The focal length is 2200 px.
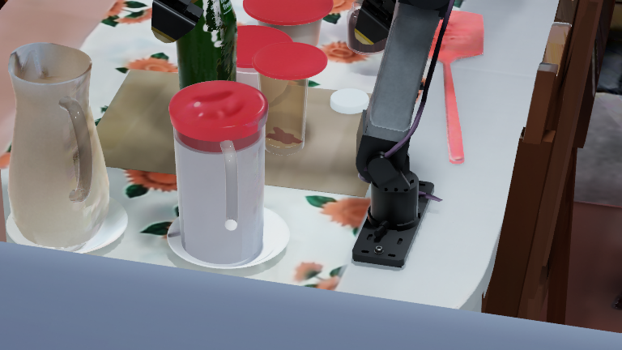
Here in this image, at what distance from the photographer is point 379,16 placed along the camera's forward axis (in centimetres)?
319.2

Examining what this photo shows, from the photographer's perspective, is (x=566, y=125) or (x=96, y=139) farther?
(x=566, y=125)

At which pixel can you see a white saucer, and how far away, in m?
(278, 231), 2.891 m

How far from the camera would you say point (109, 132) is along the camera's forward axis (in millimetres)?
3135

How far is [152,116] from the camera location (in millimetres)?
3175

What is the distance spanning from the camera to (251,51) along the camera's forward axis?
3176 millimetres

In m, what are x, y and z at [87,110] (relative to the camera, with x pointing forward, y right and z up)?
(2.805, -0.284, 0.082)

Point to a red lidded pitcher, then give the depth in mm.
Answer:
(213,182), 2763 mm

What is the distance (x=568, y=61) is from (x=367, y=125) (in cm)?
32.6

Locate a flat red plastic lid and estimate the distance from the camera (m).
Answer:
[310, 58], 3.018 m

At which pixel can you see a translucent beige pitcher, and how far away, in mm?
(69, 160), 2797 mm

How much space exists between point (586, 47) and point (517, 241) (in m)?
0.391

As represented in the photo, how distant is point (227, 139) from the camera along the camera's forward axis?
272.7 cm

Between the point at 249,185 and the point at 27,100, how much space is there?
29.9cm

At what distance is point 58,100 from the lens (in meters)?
2.756

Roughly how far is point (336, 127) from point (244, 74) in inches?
6.00

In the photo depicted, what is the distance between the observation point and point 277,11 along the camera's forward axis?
328.4 cm

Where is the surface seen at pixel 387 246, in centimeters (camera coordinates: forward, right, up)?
(285.0, 9.9, -9.3)

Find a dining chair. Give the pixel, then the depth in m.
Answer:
[536,194], 2.838 m

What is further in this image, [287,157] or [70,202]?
[287,157]

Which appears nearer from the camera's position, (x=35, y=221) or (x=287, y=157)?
(x=35, y=221)

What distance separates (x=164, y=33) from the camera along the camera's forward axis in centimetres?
271.9
